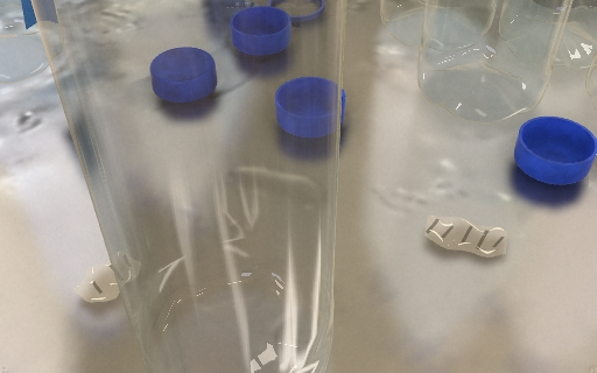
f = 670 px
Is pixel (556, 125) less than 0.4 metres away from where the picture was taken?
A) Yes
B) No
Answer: A)
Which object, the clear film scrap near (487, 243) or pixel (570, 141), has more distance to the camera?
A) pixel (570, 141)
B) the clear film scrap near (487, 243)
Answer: A)
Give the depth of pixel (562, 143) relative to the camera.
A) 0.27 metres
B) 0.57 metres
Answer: A)
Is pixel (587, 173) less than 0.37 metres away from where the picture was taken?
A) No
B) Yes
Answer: B)
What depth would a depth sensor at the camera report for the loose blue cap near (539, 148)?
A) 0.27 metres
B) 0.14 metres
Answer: A)
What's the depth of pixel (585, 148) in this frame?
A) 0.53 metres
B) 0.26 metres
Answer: B)
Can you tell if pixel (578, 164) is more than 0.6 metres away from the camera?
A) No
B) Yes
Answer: A)
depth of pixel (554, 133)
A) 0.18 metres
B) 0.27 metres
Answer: B)
